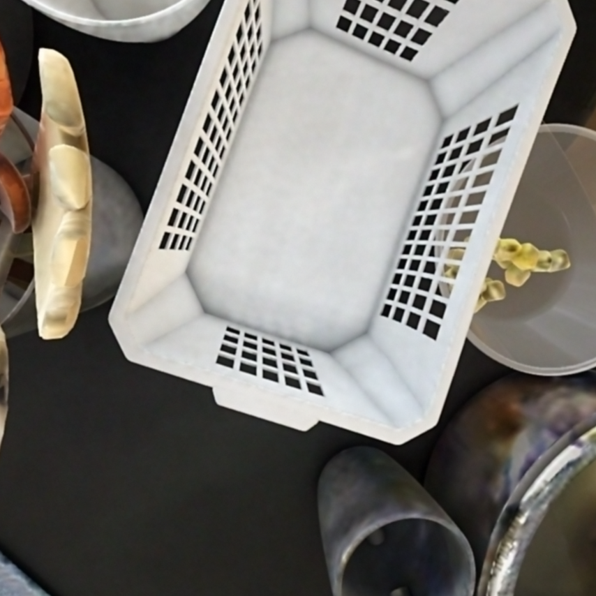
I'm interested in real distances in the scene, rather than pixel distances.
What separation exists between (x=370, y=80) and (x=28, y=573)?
0.485 meters

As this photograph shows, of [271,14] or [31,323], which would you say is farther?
[271,14]

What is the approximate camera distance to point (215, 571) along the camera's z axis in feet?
1.117

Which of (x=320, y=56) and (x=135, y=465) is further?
(x=135, y=465)

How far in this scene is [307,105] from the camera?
0.974 ft

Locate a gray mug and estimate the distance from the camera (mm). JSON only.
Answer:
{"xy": [382, 532], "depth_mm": 334}

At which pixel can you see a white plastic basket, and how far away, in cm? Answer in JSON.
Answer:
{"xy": [326, 185], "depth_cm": 30.7}

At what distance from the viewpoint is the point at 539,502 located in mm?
237

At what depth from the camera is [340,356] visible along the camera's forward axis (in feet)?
1.021

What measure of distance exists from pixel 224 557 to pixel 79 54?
0.426 meters

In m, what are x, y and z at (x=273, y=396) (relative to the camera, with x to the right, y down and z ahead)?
(-0.014, 0.053, 0.215)

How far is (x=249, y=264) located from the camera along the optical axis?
0.306m

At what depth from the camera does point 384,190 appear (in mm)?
315

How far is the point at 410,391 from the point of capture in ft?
0.807

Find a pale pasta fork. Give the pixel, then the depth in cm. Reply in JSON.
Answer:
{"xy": [70, 235], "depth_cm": 5.6}

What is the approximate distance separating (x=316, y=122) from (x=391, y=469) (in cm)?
27.3

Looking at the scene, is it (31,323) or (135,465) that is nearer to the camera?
(31,323)

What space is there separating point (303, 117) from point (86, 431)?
30.8 centimetres

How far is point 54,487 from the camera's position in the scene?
314mm

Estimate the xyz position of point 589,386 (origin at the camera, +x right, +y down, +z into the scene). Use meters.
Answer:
(0.212, 0.062, 0.294)
